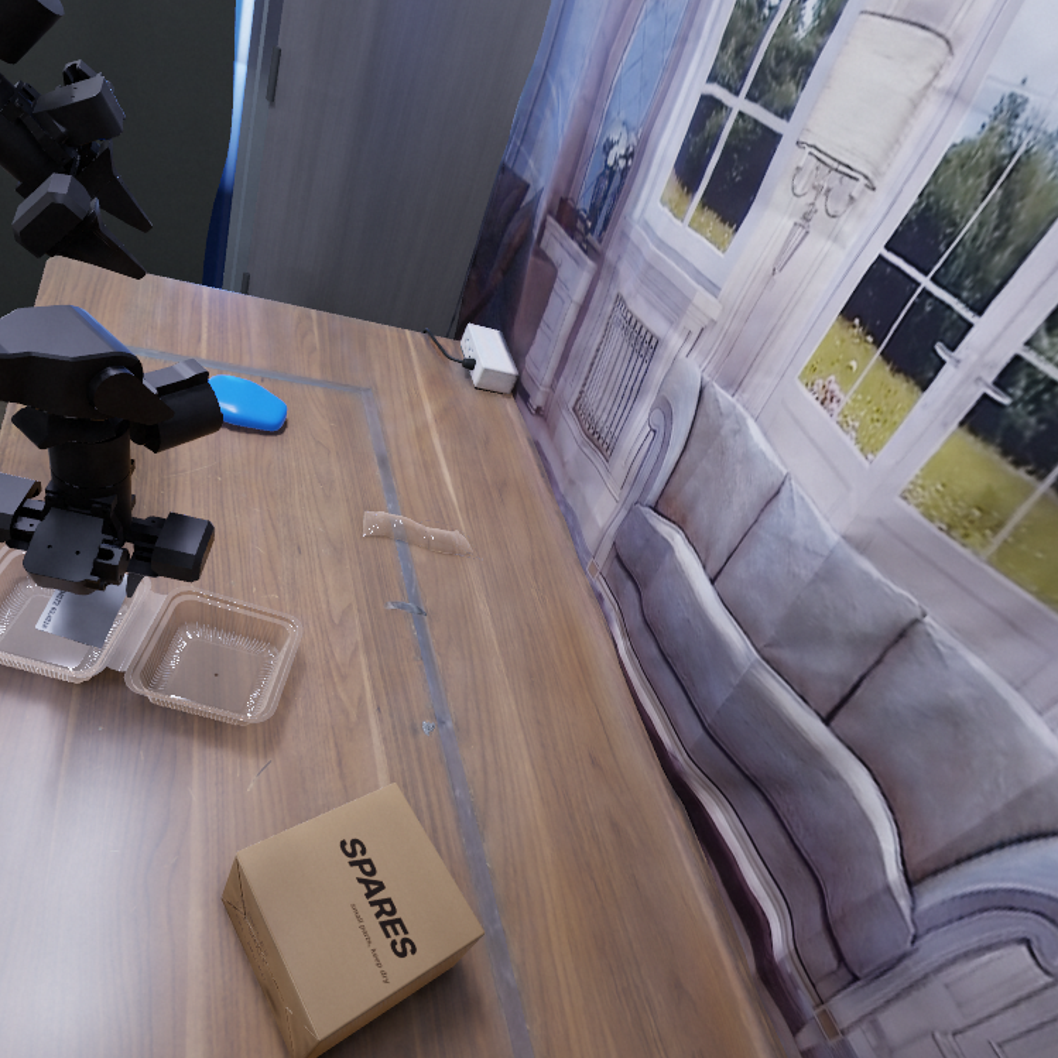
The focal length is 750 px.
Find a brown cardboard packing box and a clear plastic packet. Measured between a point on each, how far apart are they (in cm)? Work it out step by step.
Brown cardboard packing box: pixel (300, 904), depth: about 57.1 cm
Clear plastic packet: pixel (403, 530), depth: about 99.3 cm
Gap across the image: about 31.8 cm
Depth gap = 99.3 - 57.1 = 42.2 cm
Distance = sqrt(gap across the image^2 + depth gap^2) = sqrt(31.8^2 + 42.2^2) = 52.8 cm
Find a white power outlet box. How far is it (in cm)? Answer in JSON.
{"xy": [489, 373], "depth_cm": 129.9}
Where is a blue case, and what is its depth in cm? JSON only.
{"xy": [247, 394], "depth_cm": 103.1}
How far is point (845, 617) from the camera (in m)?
0.659
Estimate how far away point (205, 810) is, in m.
0.676
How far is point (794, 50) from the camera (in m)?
0.739
